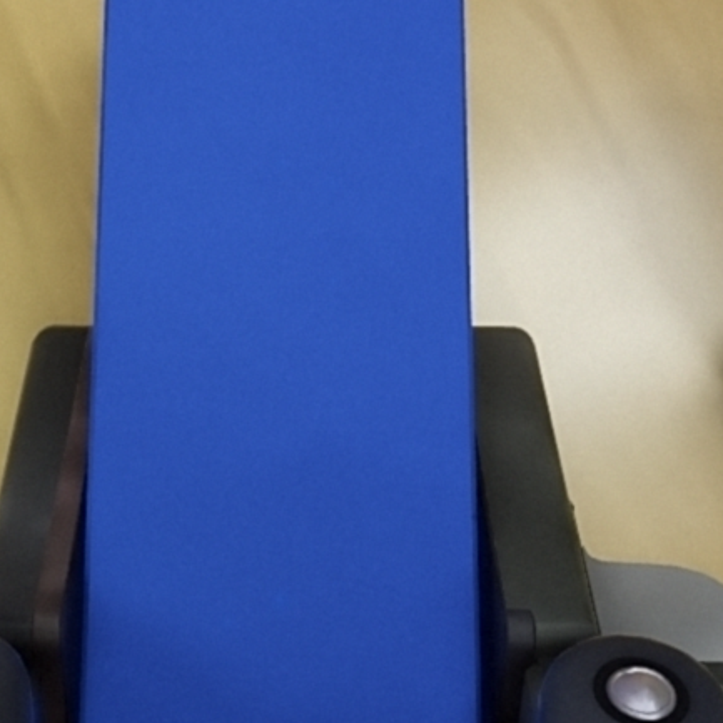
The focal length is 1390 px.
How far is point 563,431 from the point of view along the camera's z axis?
0.196 meters

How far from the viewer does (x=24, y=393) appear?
0.385 feet

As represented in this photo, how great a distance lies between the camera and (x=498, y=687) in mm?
101

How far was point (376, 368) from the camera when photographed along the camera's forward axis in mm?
103

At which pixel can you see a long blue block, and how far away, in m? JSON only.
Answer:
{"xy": [346, 623], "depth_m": 0.101}

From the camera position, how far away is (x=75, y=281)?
0.630 ft

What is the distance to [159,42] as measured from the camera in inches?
4.08

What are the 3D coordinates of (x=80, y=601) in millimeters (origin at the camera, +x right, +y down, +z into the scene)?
(-21, 18, 106)

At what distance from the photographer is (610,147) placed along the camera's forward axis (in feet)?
0.653

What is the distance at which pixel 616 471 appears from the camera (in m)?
0.196

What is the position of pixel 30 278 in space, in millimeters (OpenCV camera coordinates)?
(-46, -12, 192)
